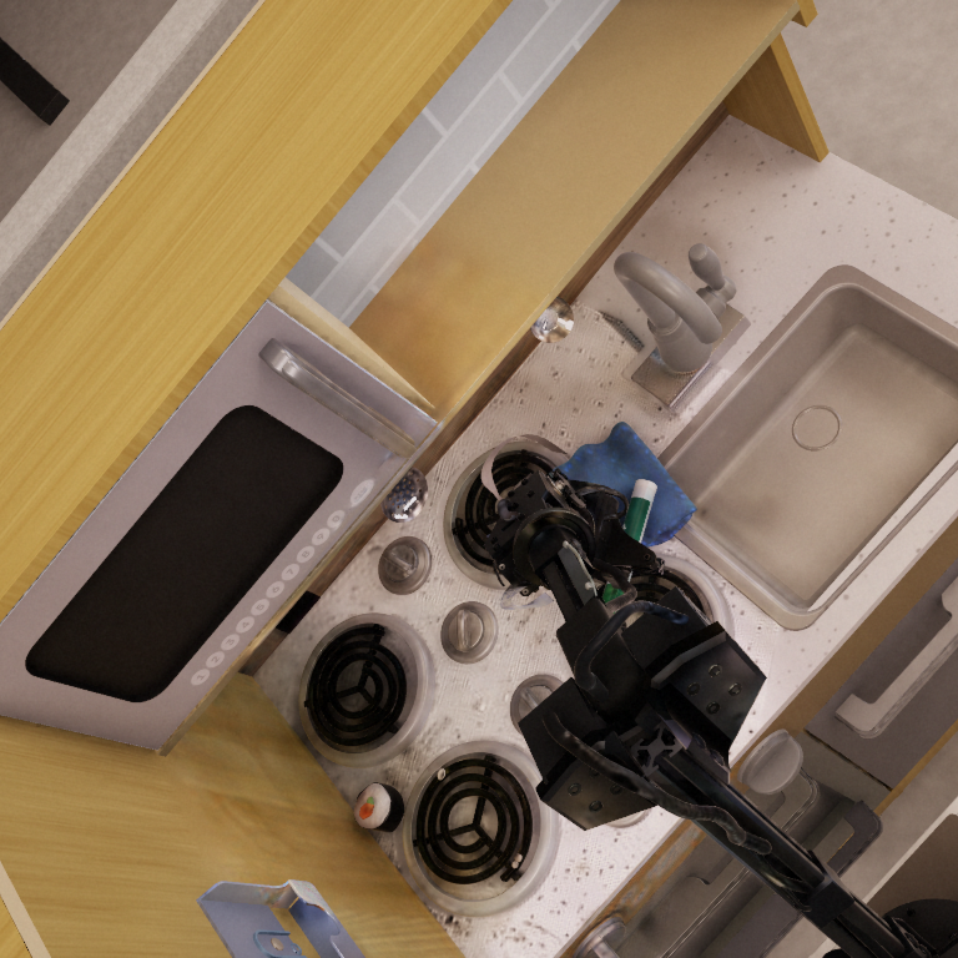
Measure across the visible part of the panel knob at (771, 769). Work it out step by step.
Real size ≈ 5.1 cm
Edge pixels: (753, 790), (798, 742)
Size in pixels = √((798 - 753)² + (790 - 742)²) = 66 px
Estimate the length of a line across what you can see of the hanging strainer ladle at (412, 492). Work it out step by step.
Real size ≈ 4.9 cm
Edge pixels: (389, 520), (425, 478)
Size in pixels = √((425 - 389)² + (520 - 478)²) = 55 px
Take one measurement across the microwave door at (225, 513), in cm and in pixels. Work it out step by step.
Real size ≈ 30.2 cm
Edge pixels: (52, 725), (352, 360)
Size in pixels = √((352 - 52)² + (725 - 360)²) = 472 px
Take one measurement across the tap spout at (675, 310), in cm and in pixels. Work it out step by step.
Real size ≈ 9.2 cm
Edge pixels: (620, 254), (709, 344)
Size in pixels = √((709 - 620)² + (344 - 254)²) = 127 px
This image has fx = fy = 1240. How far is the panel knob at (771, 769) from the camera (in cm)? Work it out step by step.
Depth = focal length · real size / size in pixels = 1240 · 5.1 / 66 = 95.8 cm
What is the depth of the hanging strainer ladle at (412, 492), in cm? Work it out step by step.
Depth = focal length · real size / size in pixels = 1240 · 4.9 / 55 = 110.5 cm
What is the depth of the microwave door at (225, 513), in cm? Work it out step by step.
Depth = focal length · real size / size in pixels = 1240 · 30.2 / 472 = 79.3 cm
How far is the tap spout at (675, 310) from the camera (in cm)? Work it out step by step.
Depth = focal length · real size / size in pixels = 1240 · 9.2 / 127 = 89.8 cm
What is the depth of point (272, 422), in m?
0.763
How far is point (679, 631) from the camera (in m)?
0.548
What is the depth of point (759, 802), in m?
1.037
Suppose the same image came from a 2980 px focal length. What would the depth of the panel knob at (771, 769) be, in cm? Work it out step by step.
Depth = focal length · real size / size in pixels = 2980 · 5.1 / 66 = 230.3 cm
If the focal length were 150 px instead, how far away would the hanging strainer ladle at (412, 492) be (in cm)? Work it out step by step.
Depth = focal length · real size / size in pixels = 150 · 4.9 / 55 = 13.4 cm
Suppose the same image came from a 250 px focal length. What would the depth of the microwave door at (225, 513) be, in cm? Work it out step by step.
Depth = focal length · real size / size in pixels = 250 · 30.2 / 472 = 16.0 cm
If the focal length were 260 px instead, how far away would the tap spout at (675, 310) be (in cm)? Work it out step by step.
Depth = focal length · real size / size in pixels = 260 · 9.2 / 127 = 18.8 cm
